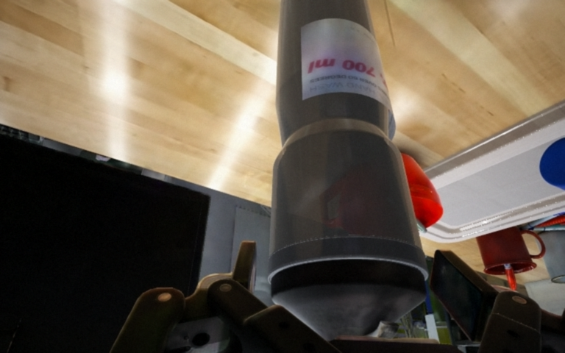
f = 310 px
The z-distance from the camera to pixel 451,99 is 13.8 inches.
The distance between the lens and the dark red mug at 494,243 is 24.6 inches.
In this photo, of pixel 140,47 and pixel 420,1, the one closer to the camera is pixel 420,1.
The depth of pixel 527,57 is 11.9 inches.
